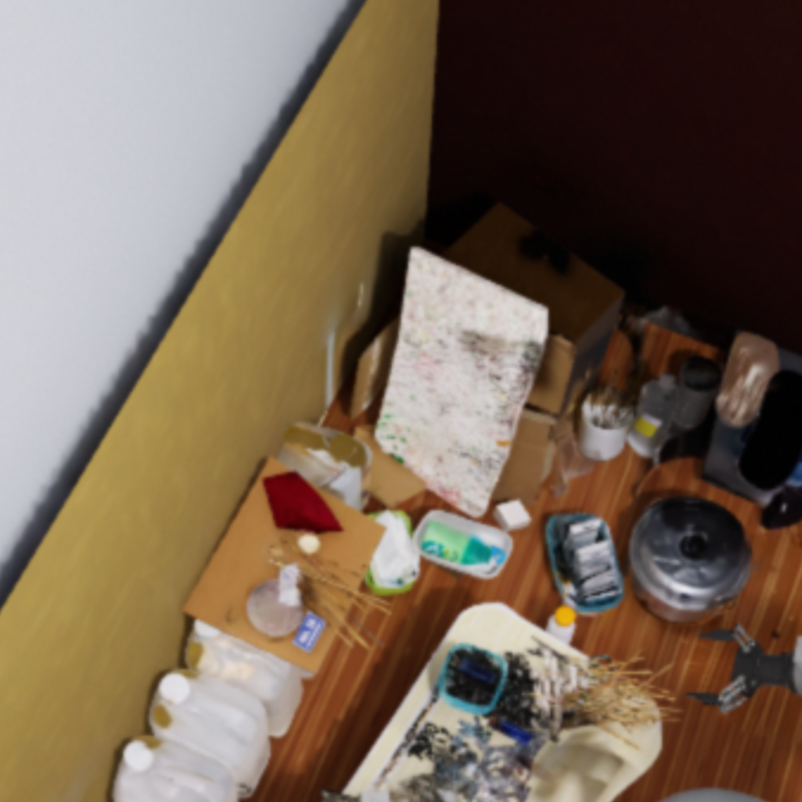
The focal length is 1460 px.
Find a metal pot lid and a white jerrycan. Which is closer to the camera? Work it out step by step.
Metal pot lid: pixel (686, 554), depth ≈ 283.0 cm
White jerrycan: pixel (183, 791), depth ≈ 244.6 cm
Comparison: 244.6 < 283.0
Answer: white jerrycan
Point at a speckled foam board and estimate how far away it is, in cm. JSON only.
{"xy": [435, 411], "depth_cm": 291.2}
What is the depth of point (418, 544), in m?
2.895
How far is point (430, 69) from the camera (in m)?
2.832
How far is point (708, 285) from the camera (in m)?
3.082
